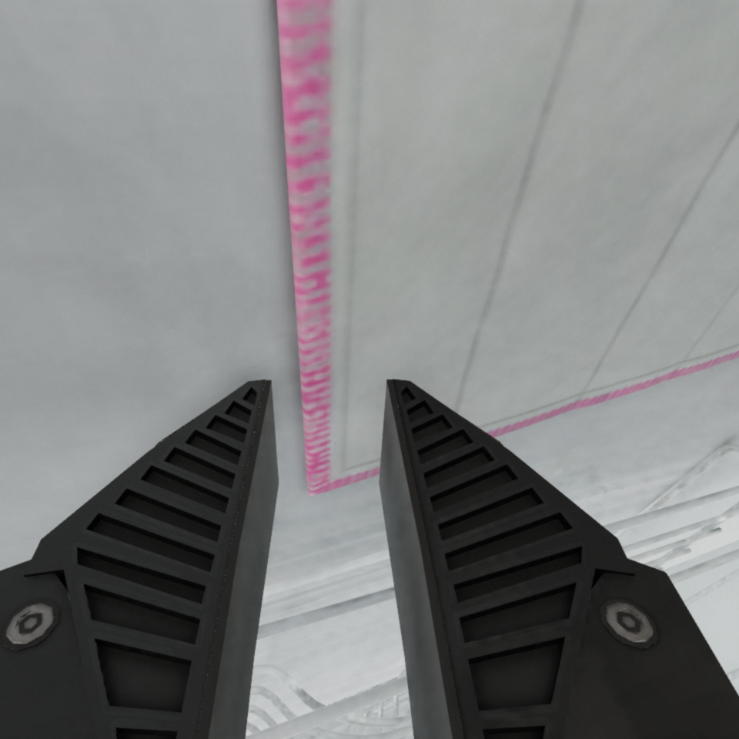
Gripper needs to go left or right to reach the wire dish rack seen at (648, 513)? Answer: Right.
The surface at (635, 332) sits on which side of the fingers, left or right? Answer: Right.
Which way, and how far, should the hand shift sideways to be centered on the surface at (372, 377)? Answer: Right 10 mm.
Which side would I find the surface at (638, 463) on relative to my fingers, left or right? Answer: Right.
